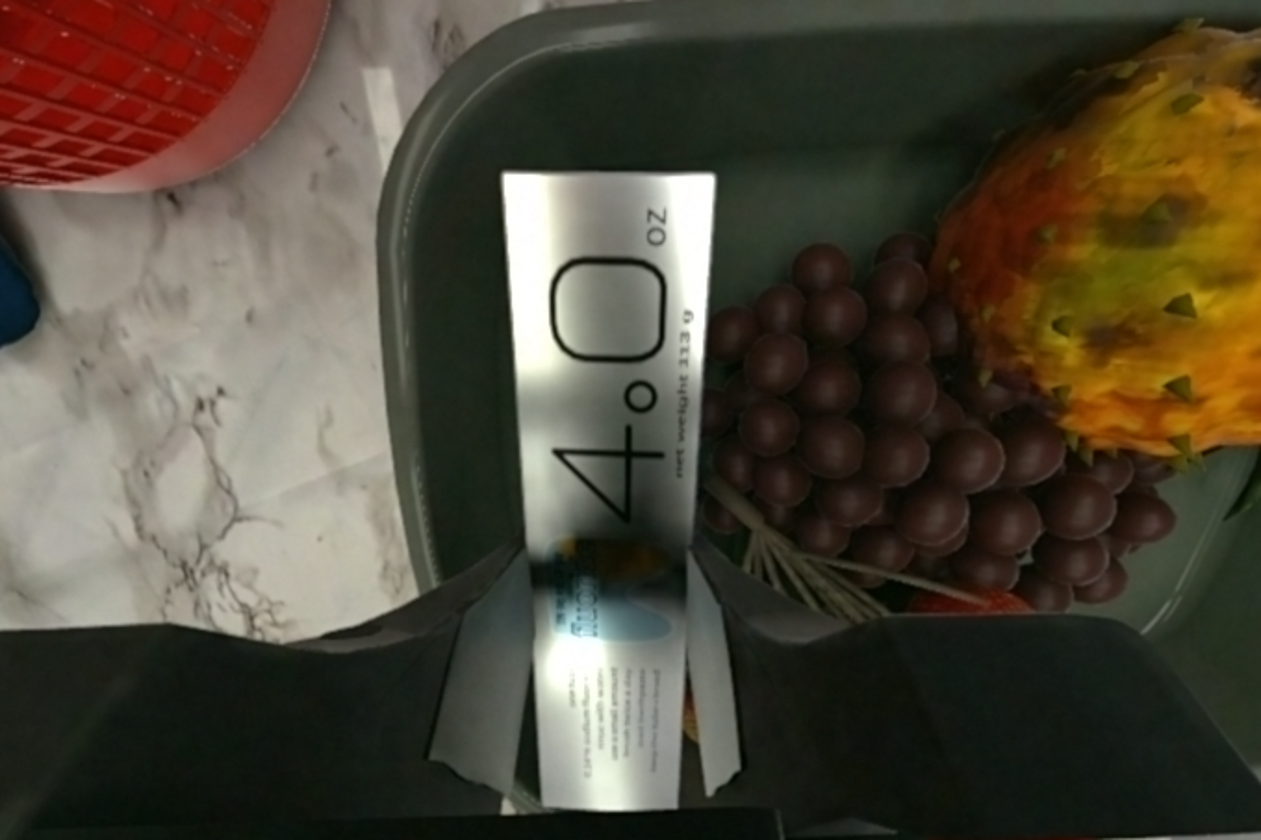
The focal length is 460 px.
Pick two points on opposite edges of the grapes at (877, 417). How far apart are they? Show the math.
Real span ≈ 15.2 cm
Endpoints: (753, 303), (1078, 602)
Span in pixels = √((1078 − 753)² + (602 − 303)²) = 442 px
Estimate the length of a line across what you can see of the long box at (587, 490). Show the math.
Real span ≈ 4.6 cm
Endpoints: (521, 490), (696, 490)
Span in pixels = 696 − 521 = 175 px
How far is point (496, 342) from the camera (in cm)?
16.8
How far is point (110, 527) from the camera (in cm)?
19.1
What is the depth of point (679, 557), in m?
0.124
